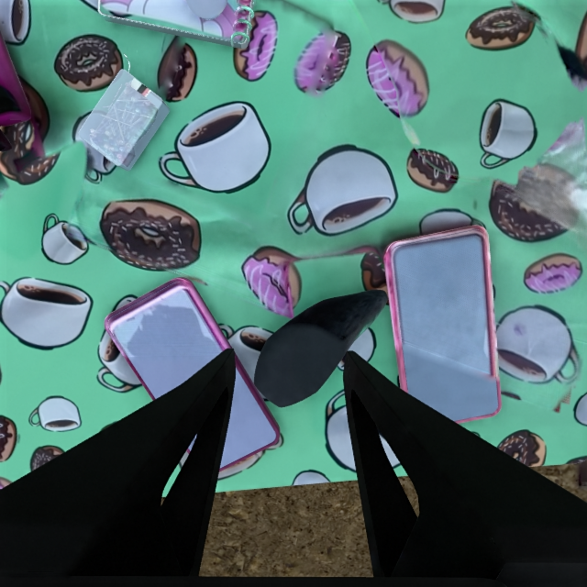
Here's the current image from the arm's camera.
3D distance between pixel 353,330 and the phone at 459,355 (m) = 0.101
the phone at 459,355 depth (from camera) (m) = 0.239
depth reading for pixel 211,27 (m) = 0.203
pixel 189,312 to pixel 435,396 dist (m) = 0.218
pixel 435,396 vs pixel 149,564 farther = pixel 435,396
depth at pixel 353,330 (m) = 0.212
